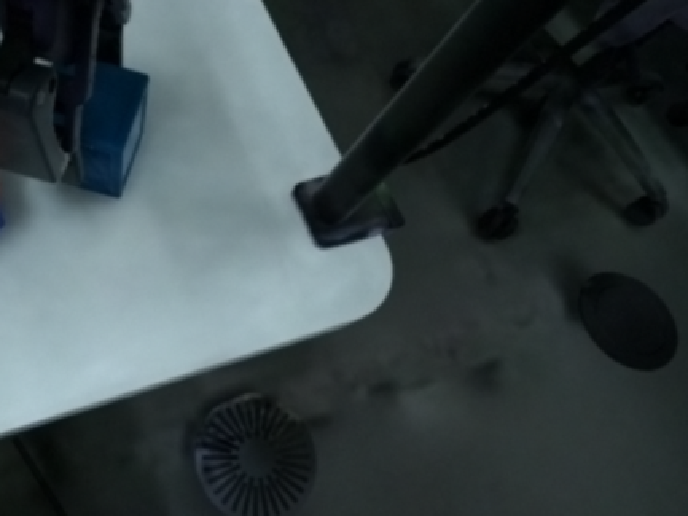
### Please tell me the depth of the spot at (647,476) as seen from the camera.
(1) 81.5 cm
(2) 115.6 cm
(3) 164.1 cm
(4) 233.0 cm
2

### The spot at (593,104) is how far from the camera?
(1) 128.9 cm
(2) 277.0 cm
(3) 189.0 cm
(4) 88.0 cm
1

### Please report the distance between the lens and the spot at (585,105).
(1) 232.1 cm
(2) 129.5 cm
2

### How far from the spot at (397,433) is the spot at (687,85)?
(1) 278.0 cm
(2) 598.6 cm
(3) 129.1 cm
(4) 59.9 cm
3

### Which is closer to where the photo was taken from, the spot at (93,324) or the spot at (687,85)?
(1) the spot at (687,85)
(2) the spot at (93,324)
2

